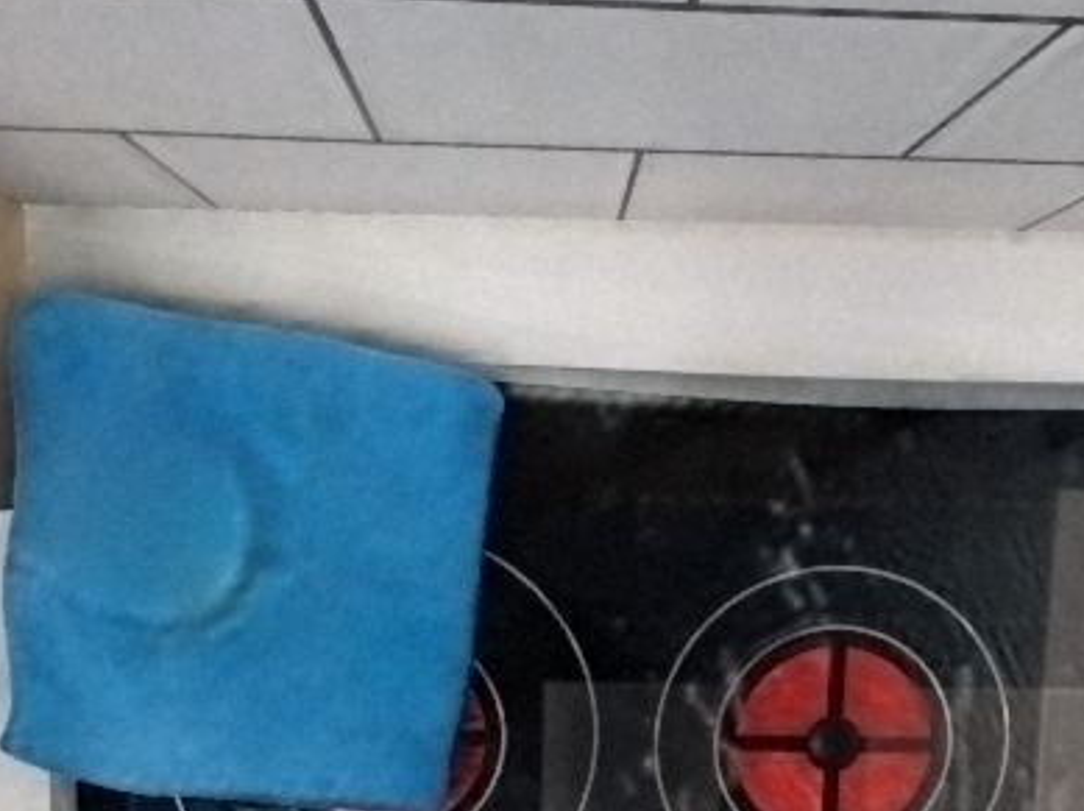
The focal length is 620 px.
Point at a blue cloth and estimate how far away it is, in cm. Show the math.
Position in the image: (163, 458)
Edges: (8, 532), (481, 587)
Size in the image = sqrt((481 - 8)**2 + (587 - 532)**2) = 476 px
True size ~ 11.0 cm
Distance from the camera = focal length * true size / size in the image = 620 * 11.0 / 476 = 14.3 cm
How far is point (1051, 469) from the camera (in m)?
0.154
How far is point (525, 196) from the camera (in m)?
0.139
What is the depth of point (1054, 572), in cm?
15.6
